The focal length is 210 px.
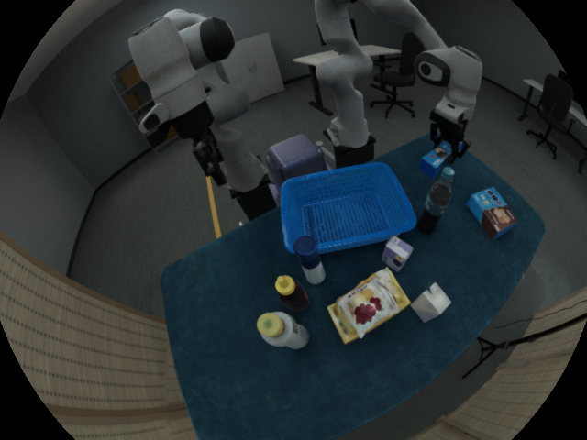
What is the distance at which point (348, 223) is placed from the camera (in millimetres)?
645

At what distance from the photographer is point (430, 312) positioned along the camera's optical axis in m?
0.372

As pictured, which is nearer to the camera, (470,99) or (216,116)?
(470,99)

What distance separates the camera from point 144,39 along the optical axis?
172 mm

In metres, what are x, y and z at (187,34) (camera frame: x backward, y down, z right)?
(-0.245, -0.332, -0.189)

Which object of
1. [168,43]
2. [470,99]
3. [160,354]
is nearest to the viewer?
[168,43]

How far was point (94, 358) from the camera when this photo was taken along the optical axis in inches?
14.45

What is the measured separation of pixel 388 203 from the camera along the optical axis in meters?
0.616

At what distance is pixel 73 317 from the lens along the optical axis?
0.373 meters

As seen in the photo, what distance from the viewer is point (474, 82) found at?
0.287 m

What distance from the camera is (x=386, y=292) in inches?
15.16

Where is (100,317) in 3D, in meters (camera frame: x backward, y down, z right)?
(-0.493, 0.356, -0.704)

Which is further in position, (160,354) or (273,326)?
(160,354)

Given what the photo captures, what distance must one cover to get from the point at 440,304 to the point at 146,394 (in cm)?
98.8

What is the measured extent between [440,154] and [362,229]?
1.091ft

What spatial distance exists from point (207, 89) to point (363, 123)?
2.230 ft

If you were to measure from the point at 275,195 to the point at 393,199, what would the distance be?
830 millimetres
